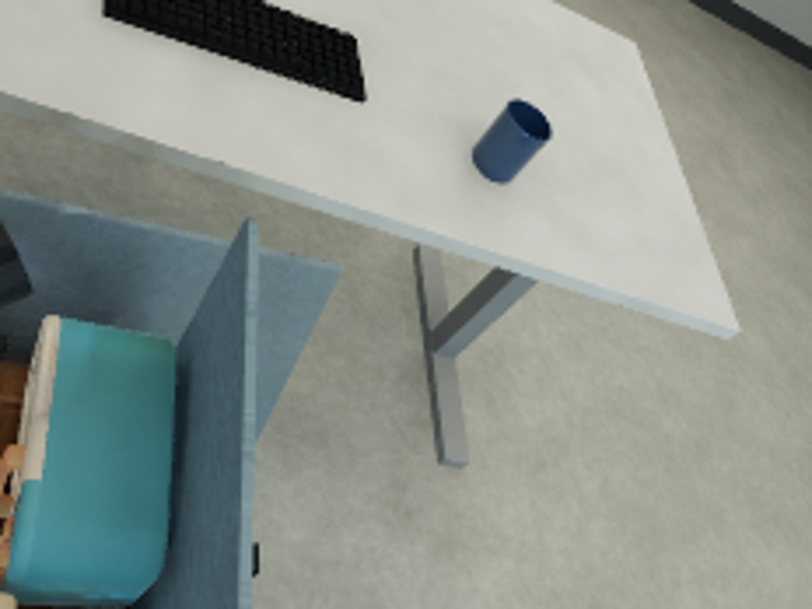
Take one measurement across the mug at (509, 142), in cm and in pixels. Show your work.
True span: about 12.4 cm
Edge pixels: (481, 174), (538, 111)
Span in pixels = sqrt((538 - 481)^2 + (174 - 111)^2) = 85 px
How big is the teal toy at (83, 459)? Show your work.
True span: about 22.2 cm
Edge pixels: (77, 604), (90, 322)
Span in pixels = sqrt((90 - 77)^2 + (604 - 322)^2) = 282 px
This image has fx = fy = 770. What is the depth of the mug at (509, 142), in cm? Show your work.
Depth = focal length * true span / span in pixels = 770 * 12.4 / 85 = 112.3 cm
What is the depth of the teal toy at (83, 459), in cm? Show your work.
Depth = focal length * true span / span in pixels = 770 * 22.2 / 282 = 60.6 cm
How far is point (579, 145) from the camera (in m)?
1.322
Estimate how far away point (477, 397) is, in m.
1.966
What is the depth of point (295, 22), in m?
1.081
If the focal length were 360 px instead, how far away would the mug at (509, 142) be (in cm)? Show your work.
Depth = focal length * true span / span in pixels = 360 * 12.4 / 85 = 52.5 cm
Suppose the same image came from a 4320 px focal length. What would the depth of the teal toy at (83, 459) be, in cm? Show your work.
Depth = focal length * true span / span in pixels = 4320 * 22.2 / 282 = 340.1 cm
